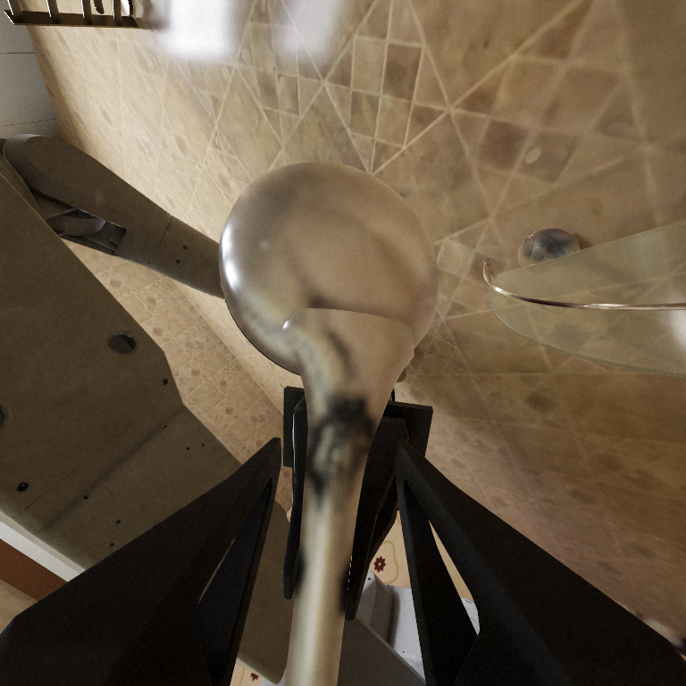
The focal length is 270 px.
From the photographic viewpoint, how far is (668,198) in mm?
287

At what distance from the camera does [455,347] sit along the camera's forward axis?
0.585m

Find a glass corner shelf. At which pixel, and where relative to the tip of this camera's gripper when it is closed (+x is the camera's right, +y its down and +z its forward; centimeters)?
[630, 306], offset (18.4, -6.7, 6.0)

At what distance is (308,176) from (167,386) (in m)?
0.370

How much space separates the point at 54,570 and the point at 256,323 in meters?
1.866

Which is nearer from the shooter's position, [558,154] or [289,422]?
[289,422]

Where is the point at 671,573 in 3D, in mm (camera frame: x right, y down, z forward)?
(727, 509, 597)

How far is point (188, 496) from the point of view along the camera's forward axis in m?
0.369

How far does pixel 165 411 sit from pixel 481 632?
0.423m

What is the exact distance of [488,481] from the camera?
820 mm

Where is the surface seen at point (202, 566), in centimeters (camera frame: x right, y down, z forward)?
(-2.7, 4.3, 5.1)

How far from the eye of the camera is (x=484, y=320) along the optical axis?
0.502 meters

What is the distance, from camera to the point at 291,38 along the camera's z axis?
0.414m

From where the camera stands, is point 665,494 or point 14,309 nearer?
point 14,309

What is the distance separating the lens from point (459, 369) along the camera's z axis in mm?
614

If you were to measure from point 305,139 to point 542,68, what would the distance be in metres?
0.365

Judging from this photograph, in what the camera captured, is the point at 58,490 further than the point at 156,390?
No

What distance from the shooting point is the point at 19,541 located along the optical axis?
1.095m
